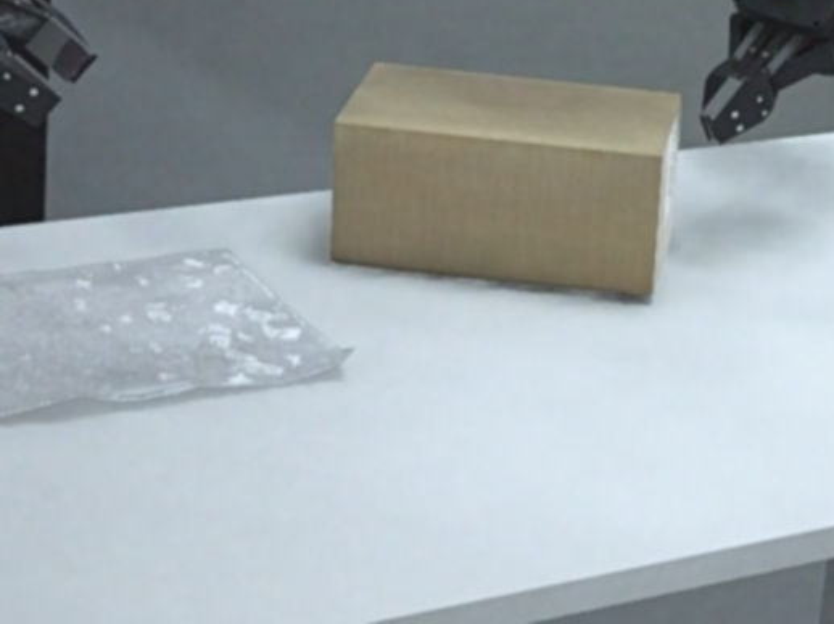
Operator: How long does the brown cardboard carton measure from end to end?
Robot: 23cm.
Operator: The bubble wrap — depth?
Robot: 173cm.
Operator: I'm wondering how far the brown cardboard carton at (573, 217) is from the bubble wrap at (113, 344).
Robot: 33cm.
